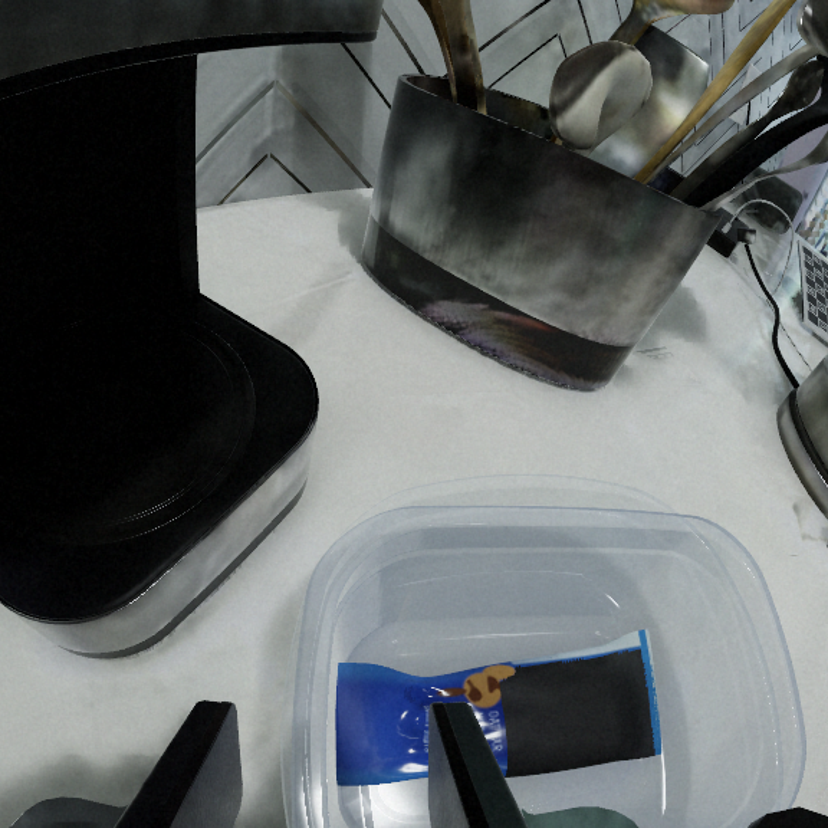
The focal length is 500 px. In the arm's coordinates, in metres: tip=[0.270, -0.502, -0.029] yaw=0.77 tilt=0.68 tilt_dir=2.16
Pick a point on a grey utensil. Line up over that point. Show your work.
Grey utensil: pixel (605, 94)
Where the gripper would land: (324, 756)
Offset right in the picture: about 0.120 m
Offset up in the picture: about 0.240 m
Picture right, in the arm's axes = (cos(yaw), sin(yaw)) = (cos(0.77), sin(0.77)) = (0.718, 0.696)
Picture up, in the arm's axes = (-sin(yaw), cos(yaw)) = (-0.696, 0.718)
Move = offset right * picture right + offset up * picture up = 0.120 * (0.718, 0.696) + 0.240 * (-0.696, 0.718) = (-0.081, 0.256) m
Goal = tip + move = (0.270, -0.502) + (-0.081, 0.256) = (0.189, -0.246) m
Length of the move = sqrt((-0.081)^2 + 0.256^2) = 0.269 m
Lined up already (within 0.02 m)? 0.269 >= 0.02, so no
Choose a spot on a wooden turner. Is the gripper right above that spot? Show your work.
Wooden turner: pixel (700, 108)
Where the gripper would land: (324, 756)
Offset right in the picture: about 0.184 m
Offset up in the picture: about 0.248 m
Picture right, in the arm's axes = (cos(yaw), sin(yaw)) = (cos(0.77), sin(0.77)) = (0.718, 0.696)
Picture up, in the arm's axes = (-sin(yaw), cos(yaw)) = (-0.696, 0.718)
Move = offset right * picture right + offset up * picture up = 0.184 * (0.718, 0.696) + 0.248 * (-0.696, 0.718) = (-0.040, 0.306) m
Goal = tip + move = (0.270, -0.502) + (-0.040, 0.306) = (0.230, -0.196) m
Length of the move = sqrt((-0.040)^2 + 0.306^2) = 0.309 m
Lined up (within 0.02 m)? 0.309 >= 0.02, so no
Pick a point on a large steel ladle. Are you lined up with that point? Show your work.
Large steel ladle: pixel (758, 88)
Where the gripper would land: (324, 756)
Offset right in the picture: about 0.196 m
Offset up in the picture: about 0.222 m
Picture right, in the arm's axes = (cos(yaw), sin(yaw)) = (cos(0.77), sin(0.77)) = (0.718, 0.696)
Picture up, in the arm's axes = (-sin(yaw), cos(yaw)) = (-0.696, 0.718)
Move = offset right * picture right + offset up * picture up = 0.196 * (0.718, 0.696) + 0.222 * (-0.696, 0.718) = (-0.014, 0.296) m
Goal = tip + move = (0.270, -0.502) + (-0.014, 0.296) = (0.256, -0.206) m
Length of the move = sqrt((-0.014)^2 + 0.296^2) = 0.296 m
Lined up (within 0.02 m)? 0.296 >= 0.02, so no
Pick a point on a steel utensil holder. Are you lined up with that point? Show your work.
Steel utensil holder: pixel (452, 213)
Where the gripper would land: (324, 756)
Offset right in the picture: about 0.059 m
Offset up in the picture: about 0.241 m
Picture right, in the arm's axes = (cos(yaw), sin(yaw)) = (cos(0.77), sin(0.77)) = (0.718, 0.696)
Picture up, in the arm's axes = (-sin(yaw), cos(yaw)) = (-0.696, 0.718)
Move = offset right * picture right + offset up * picture up = 0.059 * (0.718, 0.696) + 0.241 * (-0.696, 0.718) = (-0.125, 0.214) m
Goal = tip + move = (0.270, -0.502) + (-0.125, 0.214) = (0.145, -0.288) m
Length of the move = sqrt((-0.125)^2 + 0.214^2) = 0.248 m
Lined up (within 0.02 m)? 0.248 >= 0.02, so no
